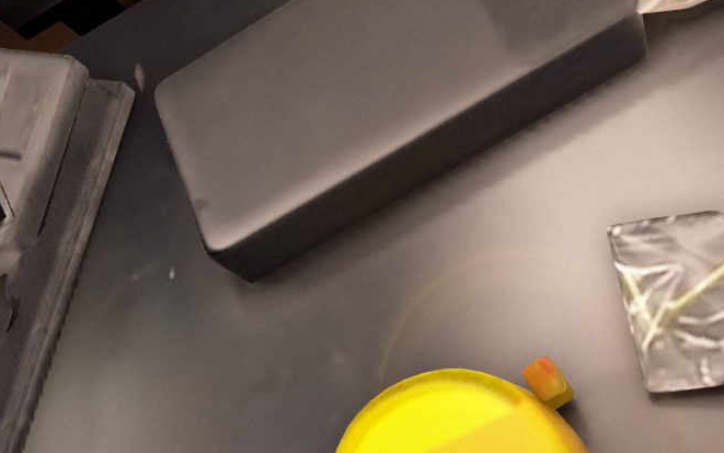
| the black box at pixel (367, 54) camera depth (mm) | 302 |
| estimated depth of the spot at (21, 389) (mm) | 339 |
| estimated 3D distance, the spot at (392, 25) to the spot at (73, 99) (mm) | 116 |
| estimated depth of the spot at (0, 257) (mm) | 327 |
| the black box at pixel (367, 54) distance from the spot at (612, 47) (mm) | 74 |
